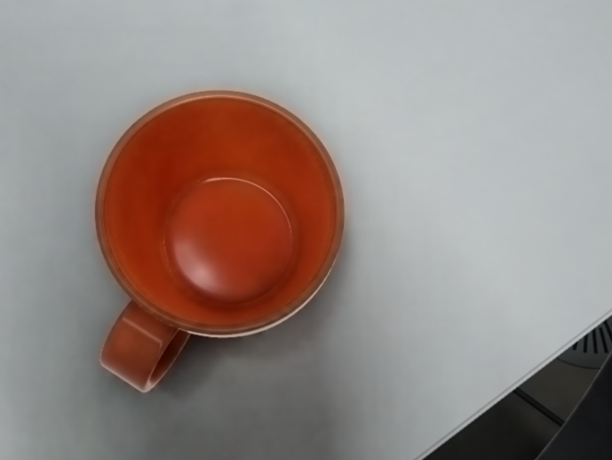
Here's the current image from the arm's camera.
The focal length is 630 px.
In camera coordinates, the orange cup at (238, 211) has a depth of 18.7 cm.
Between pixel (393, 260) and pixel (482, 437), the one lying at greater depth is pixel (482, 437).
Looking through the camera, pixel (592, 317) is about 19.1 cm away.
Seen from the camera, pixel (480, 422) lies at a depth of 82.5 cm.
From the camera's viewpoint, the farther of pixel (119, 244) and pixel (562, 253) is pixel (562, 253).
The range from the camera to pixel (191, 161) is 18.0 cm.
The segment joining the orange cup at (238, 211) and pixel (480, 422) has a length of 72.7 cm.
